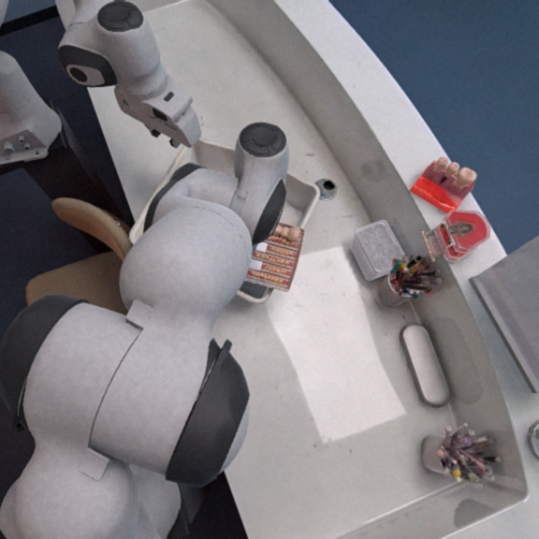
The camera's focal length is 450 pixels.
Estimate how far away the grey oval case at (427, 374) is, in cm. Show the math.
Physical span ≈ 17.5 cm
Endpoints: (410, 323), (439, 407)
Span in pixels = √((439 - 410)² + (407 - 323)²) = 89 px
Distance from the camera = focal length × physical span / span in pixels = 450 × 17.5 / 89 = 88.5 cm
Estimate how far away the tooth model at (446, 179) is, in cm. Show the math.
Physical span ≈ 9.3 cm
Endpoints: (431, 204), (457, 162)
Span in pixels = √((457 - 431)² + (204 - 162)²) = 49 px
Distance from the camera = focal length × physical span / span in pixels = 450 × 9.3 / 49 = 85.4 cm
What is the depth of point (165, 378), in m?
0.34
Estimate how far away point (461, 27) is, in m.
2.15
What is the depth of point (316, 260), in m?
1.04
